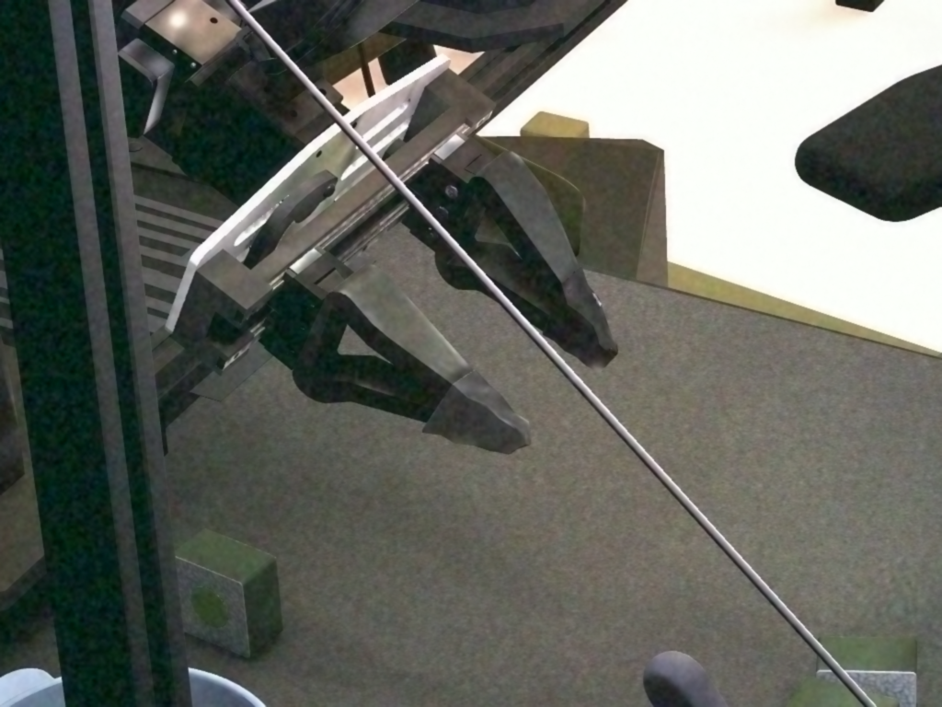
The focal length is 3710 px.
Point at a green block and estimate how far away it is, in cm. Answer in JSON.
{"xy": [225, 572], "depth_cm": 143.3}
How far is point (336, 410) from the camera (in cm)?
159.2
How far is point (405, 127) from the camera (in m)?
1.327
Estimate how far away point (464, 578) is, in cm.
148.5
